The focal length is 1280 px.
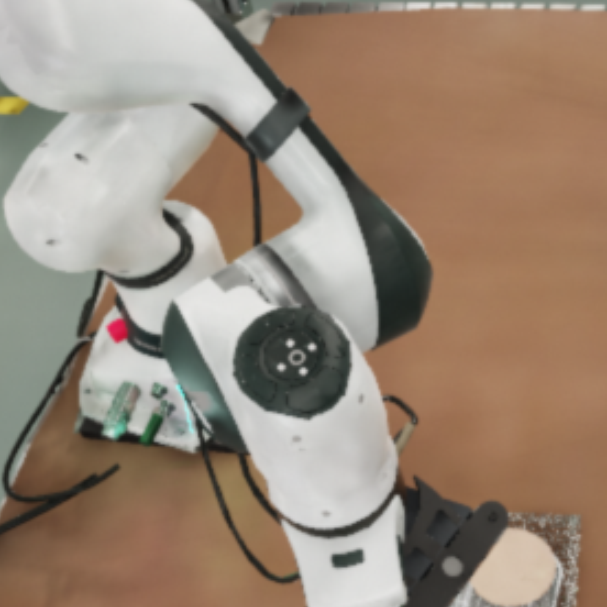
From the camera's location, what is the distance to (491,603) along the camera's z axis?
1184mm

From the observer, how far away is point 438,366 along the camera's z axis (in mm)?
1381

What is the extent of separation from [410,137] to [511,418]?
0.45 m

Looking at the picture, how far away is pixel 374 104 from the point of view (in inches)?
65.94

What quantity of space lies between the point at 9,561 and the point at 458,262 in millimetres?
597

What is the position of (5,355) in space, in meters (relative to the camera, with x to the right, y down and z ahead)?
(-0.589, 0.103, 2.538)

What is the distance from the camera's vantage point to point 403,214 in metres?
1.54

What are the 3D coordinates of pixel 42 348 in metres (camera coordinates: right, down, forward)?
(-0.513, 0.090, 2.529)

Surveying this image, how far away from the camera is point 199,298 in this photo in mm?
812

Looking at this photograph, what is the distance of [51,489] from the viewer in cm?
138.1

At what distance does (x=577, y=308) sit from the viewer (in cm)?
139.3

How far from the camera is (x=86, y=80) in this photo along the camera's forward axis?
2.593ft

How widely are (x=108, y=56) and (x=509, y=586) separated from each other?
25.39 inches

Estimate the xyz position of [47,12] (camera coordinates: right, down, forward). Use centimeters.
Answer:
(-15.1, -17.1, 77.3)

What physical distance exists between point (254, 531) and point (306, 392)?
604 millimetres

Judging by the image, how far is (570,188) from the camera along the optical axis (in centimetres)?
151.0
